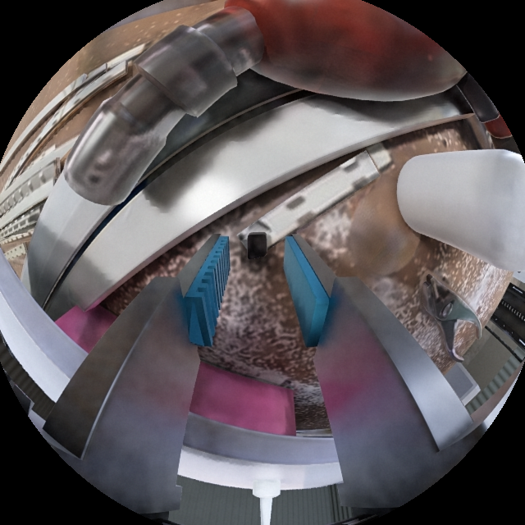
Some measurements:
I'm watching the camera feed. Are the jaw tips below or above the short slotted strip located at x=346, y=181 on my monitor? below
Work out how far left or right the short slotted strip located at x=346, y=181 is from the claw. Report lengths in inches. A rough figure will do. right by 2
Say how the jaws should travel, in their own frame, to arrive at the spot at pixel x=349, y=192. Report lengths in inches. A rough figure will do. right by 2 / up by 1 / forward by 1
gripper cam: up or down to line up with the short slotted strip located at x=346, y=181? up
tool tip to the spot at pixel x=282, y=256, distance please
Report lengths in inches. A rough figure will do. 1
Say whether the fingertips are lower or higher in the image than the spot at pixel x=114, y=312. higher
